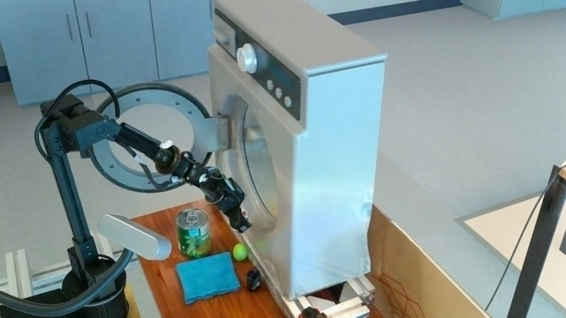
What's the 3D distance the small black bottle at 254,284 to the blue folded cloth at 219,281, in m?
Answer:
0.072
Tell me the distance between the camera and the spot at pixel 16,282. [m]
Answer:
1.111
What's the distance between the grey washing machine soap drawer at 223,29 and the white washing machine dial at 249,58, in m?
Answer:
0.139
How far away does the blue folded cloth at 219,281 sit from the point where this was shot, in m?
Answer:
1.145
Compute the norm of the vector from the spot at pixel 257,144 to the spot at pixel 247,134. [m]
Answer:
0.035
At what distance from the camera does the small black bottle at 254,284 appear, in m?
Answer:
1.122
In this picture, how far from the camera is the white washing machine dial at 249,58, in m?
Answer:
0.972
Estimate how far the spot at pixel 16,282 lies from the spot at pixel 267,315 in the physical scene. [m]
Answer:
0.476
